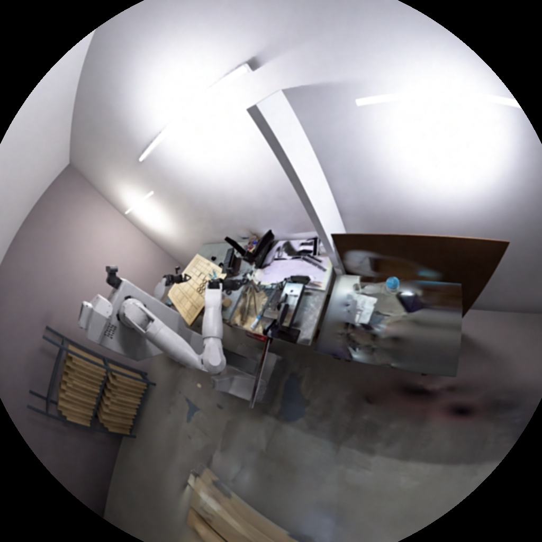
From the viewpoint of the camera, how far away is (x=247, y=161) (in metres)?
1.05

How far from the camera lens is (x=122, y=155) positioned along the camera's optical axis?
51.22 inches

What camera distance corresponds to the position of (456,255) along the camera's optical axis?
0.72 metres

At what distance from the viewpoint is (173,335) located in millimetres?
838

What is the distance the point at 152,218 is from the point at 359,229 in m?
2.32

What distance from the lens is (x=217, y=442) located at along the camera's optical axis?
1.71 m

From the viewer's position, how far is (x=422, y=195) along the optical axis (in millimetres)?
769

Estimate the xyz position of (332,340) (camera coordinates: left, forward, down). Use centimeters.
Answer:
(-33.7, 106.0, 38.1)

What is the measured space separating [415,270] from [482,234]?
1.620ft

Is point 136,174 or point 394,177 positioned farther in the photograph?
point 136,174

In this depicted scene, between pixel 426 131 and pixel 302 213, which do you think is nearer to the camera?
pixel 426 131

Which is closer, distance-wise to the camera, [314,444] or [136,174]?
[314,444]

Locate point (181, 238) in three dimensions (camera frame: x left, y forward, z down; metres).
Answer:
(1.132, 2.412, -0.411)

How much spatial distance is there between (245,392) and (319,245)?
1.35m

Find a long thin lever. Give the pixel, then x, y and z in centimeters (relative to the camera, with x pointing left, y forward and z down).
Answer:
(260, 368), at (5.3, 98.2, 50.4)

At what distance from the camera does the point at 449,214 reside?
75.4 cm

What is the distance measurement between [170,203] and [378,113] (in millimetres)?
1842

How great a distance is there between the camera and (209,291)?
3.514 feet
